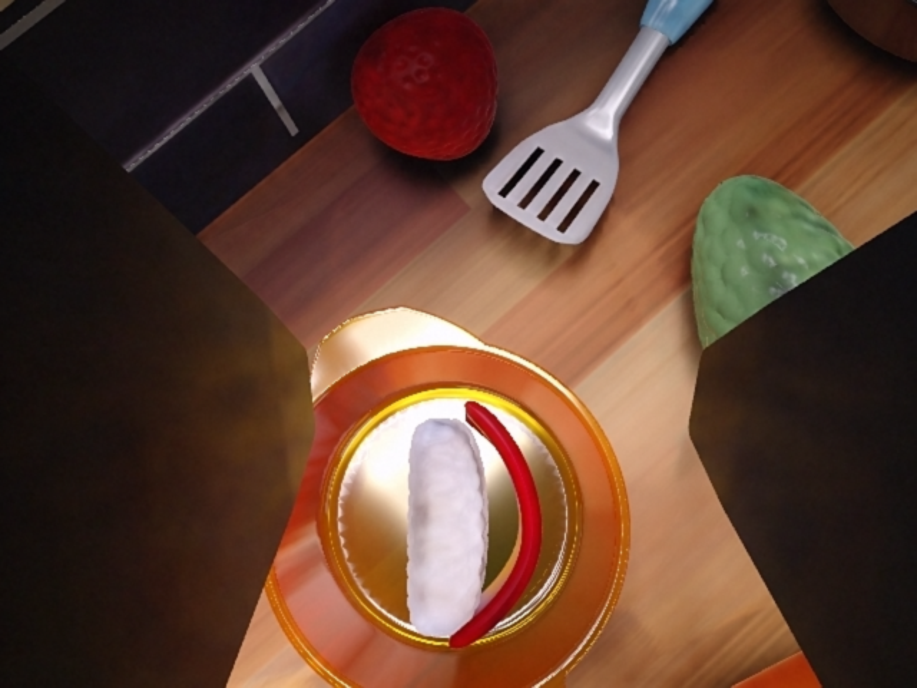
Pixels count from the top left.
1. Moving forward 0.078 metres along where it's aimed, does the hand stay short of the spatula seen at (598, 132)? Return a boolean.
True
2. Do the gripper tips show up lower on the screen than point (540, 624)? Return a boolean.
False
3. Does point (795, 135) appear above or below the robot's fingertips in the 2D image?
Above
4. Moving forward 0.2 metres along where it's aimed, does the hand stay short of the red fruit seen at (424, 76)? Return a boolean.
False
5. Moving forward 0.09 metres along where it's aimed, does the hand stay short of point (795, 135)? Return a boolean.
True
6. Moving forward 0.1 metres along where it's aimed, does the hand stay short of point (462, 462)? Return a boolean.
False
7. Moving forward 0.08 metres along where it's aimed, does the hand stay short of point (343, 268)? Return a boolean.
True
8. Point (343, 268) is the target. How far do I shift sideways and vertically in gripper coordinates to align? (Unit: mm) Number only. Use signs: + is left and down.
(39, 39)
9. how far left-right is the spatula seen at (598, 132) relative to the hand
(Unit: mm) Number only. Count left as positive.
-36
